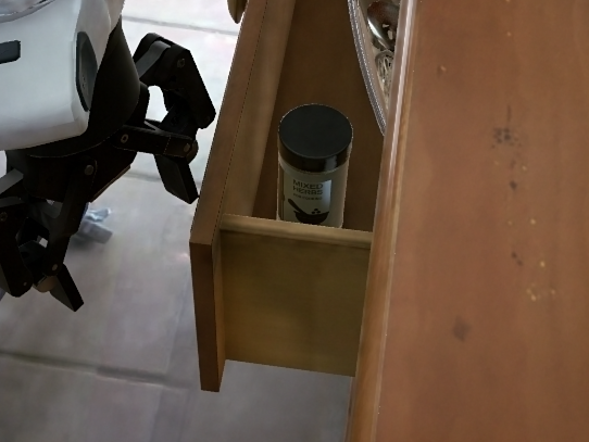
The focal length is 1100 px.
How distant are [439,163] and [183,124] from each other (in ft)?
0.709

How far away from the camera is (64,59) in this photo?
0.436 meters

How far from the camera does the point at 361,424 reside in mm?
366

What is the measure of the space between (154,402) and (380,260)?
969mm

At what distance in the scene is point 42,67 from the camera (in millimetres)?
435

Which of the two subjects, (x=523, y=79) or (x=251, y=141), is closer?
(x=523, y=79)

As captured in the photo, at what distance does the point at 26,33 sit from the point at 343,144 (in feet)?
0.820

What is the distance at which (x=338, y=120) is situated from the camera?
661 mm

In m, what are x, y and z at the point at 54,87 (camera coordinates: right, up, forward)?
(-0.094, 0.052, 0.431)

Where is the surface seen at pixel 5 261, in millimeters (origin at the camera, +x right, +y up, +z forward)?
(-141, -20, 538)

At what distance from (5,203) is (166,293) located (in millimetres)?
909

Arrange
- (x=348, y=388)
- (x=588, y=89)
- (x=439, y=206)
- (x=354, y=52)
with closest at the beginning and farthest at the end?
(x=439, y=206), (x=588, y=89), (x=354, y=52), (x=348, y=388)

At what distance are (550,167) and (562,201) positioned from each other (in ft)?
0.056

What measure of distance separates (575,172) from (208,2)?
1.398m

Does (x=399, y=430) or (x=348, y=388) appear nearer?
(x=399, y=430)

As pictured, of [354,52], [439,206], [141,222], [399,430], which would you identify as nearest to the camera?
[399,430]

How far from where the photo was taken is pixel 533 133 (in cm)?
44.5

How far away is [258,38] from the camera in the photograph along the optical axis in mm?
638

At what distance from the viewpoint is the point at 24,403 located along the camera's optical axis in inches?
52.04

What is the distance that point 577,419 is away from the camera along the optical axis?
367 millimetres

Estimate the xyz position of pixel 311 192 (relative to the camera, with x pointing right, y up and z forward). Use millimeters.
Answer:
(10, 17, 668)

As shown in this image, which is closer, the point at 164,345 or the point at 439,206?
the point at 439,206

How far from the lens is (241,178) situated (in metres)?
0.643
